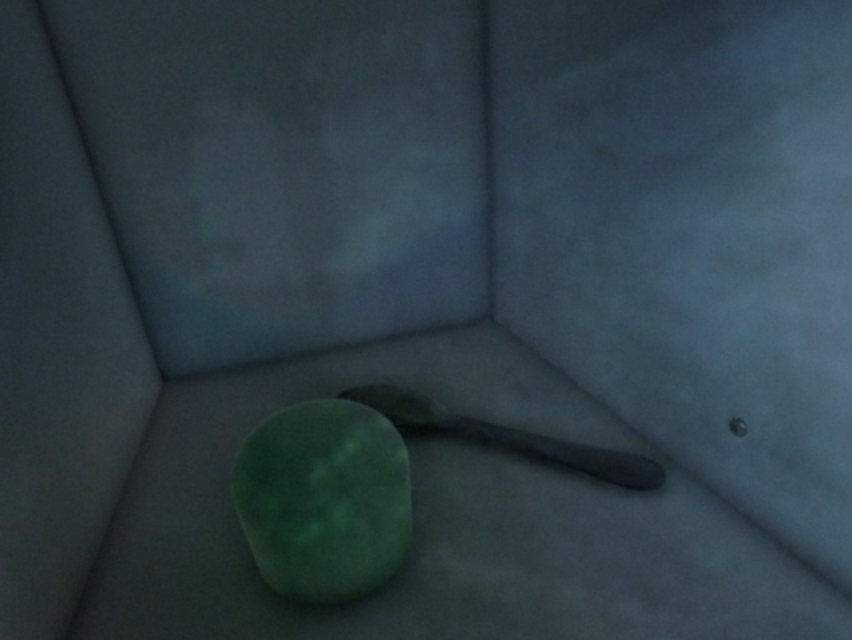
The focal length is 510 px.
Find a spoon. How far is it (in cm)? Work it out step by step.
Pixel: (405, 410)
Opposite edges: (341, 392), (665, 476)
Span in the image = √((665 − 341)² + (476 − 392)²) = 335 px
Actual span ≈ 16.0 cm
Distance from the camera = focal length × actual span / span in the image = 510 × 16.0 / 335 = 24.4 cm
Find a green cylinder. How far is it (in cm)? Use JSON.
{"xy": [329, 501], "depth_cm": 15.2}
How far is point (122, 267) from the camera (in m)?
0.310
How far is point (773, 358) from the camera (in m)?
0.159
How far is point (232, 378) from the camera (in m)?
0.338
